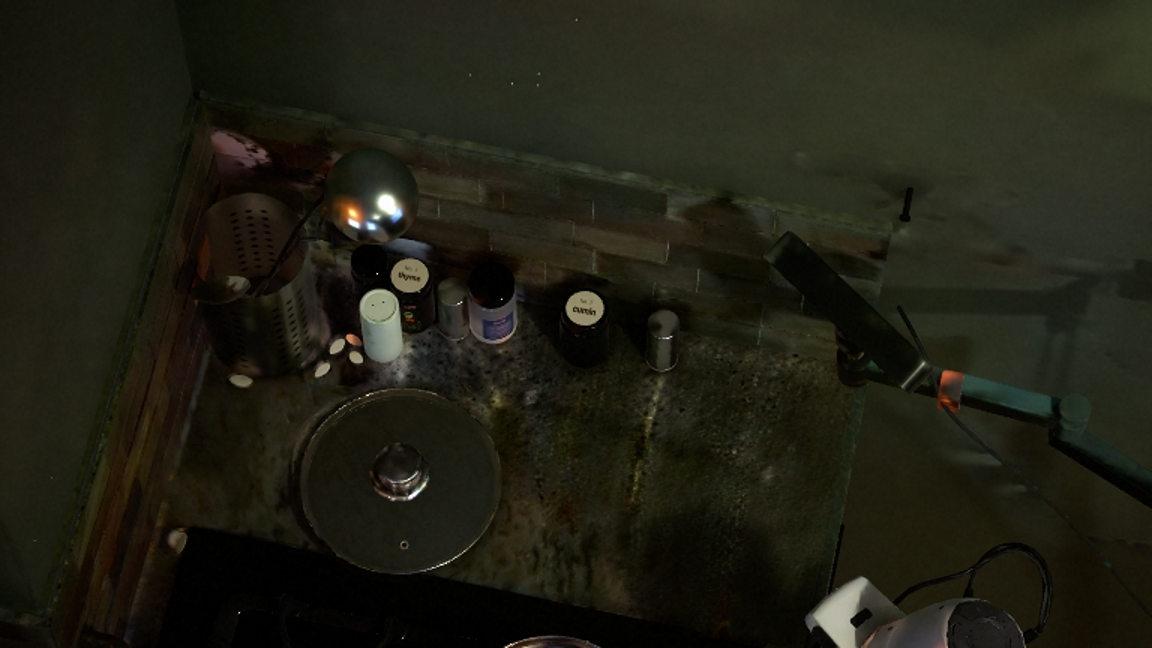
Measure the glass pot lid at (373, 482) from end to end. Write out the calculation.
Actual size ≈ 19.3 cm
Opposite edges: (300, 482), (502, 482)
Apparent size = 502 - 300 = 202 px
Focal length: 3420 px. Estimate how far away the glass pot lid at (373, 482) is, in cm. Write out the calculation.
Depth = focal length × actual size / apparent size = 3420 × 19.3 / 202 = 326.8 cm
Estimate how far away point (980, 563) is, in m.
2.93
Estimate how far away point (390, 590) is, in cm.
322.2
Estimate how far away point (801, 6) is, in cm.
275.7
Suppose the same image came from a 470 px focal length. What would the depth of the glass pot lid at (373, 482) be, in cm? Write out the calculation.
Depth = focal length × actual size / apparent size = 470 × 19.3 / 202 = 44.9 cm
